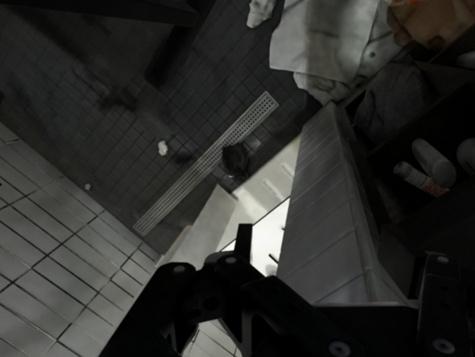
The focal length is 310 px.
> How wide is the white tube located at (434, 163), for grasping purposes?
3.2 centimeters.
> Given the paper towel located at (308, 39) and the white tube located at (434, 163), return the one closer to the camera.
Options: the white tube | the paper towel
the white tube
